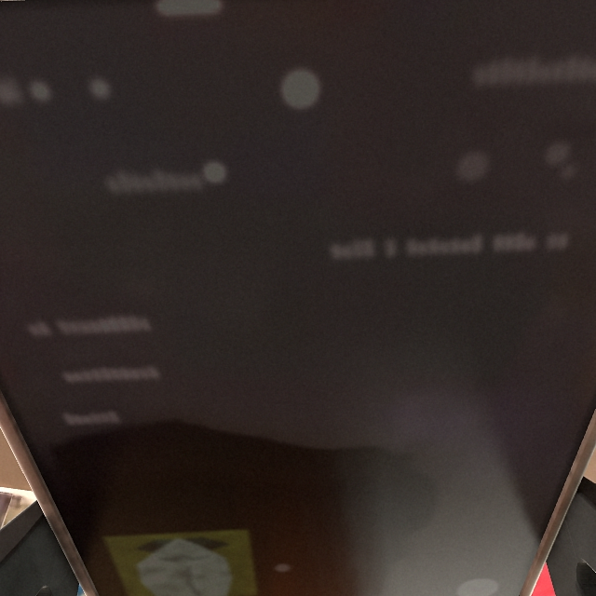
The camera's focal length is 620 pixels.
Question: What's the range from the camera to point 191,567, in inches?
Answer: 4.0in

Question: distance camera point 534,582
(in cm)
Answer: 10.8cm

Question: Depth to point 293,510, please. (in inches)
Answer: 3.6in

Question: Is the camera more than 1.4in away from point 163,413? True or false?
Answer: True

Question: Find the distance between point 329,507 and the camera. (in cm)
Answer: 9.2cm

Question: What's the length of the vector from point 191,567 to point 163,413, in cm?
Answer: 3.8cm

